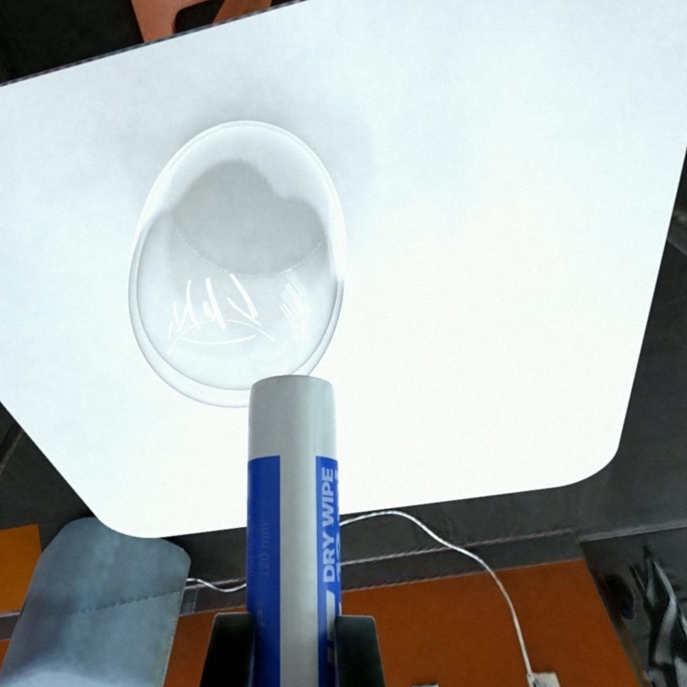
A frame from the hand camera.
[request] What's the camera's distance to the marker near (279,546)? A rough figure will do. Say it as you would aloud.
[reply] nine centimetres
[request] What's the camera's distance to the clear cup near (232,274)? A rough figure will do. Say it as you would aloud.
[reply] fifteen centimetres
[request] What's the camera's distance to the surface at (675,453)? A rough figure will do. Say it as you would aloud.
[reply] one hundred forty-four centimetres
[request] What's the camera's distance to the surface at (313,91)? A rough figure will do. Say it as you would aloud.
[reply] twenty-two centimetres
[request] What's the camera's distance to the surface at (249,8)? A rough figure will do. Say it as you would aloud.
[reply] thirty-six centimetres
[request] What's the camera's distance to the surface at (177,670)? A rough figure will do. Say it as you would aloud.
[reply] one hundred sixty centimetres
